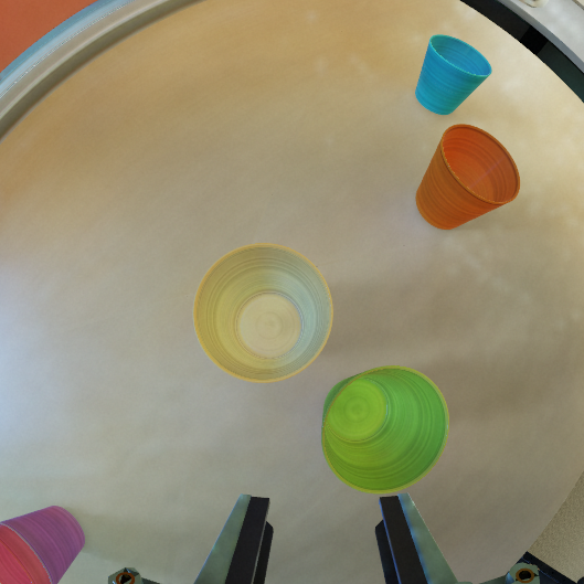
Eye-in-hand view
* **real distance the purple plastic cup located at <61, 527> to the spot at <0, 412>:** 0.15 m.
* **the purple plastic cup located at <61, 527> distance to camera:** 0.17 m.
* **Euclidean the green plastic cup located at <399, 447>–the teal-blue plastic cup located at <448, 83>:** 0.35 m.
